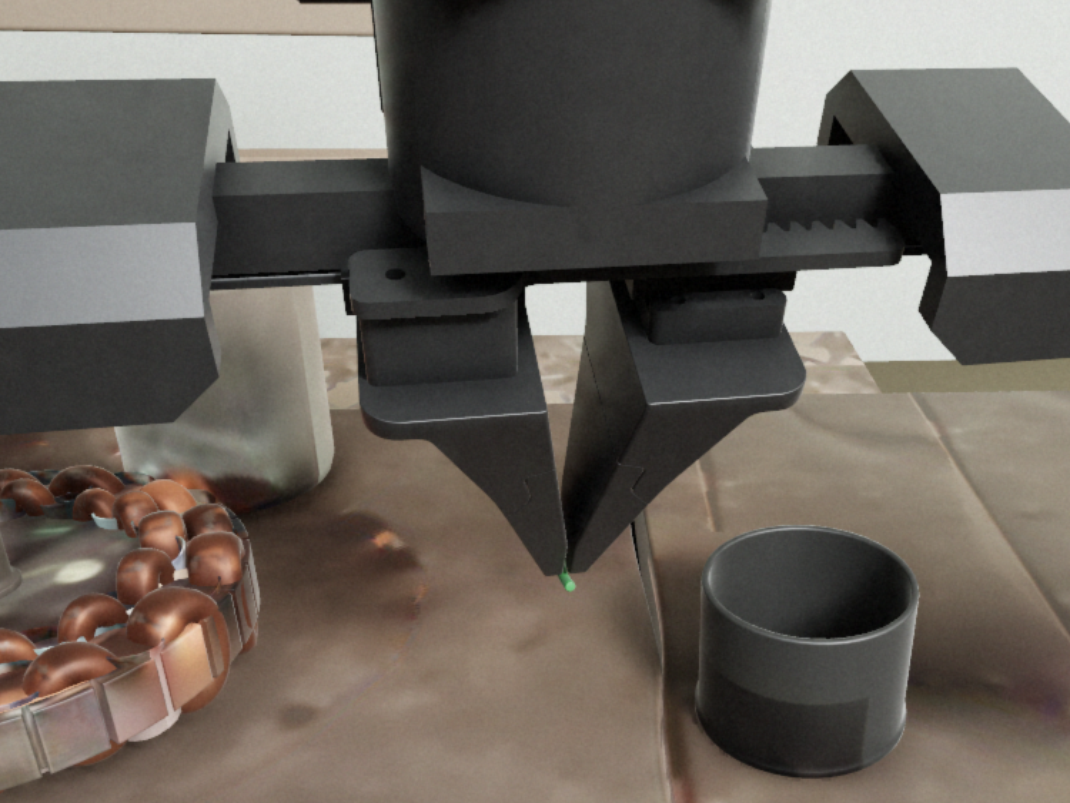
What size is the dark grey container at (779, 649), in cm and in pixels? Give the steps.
True size: about 7.3 cm
Edges: (790, 777), (816, 526)
Size in pixels = sqrt((816 - 790)^2 + (777 - 526)^2) = 252 px
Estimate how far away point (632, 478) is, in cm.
20.6
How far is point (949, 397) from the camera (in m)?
0.52
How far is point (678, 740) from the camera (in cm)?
31.1
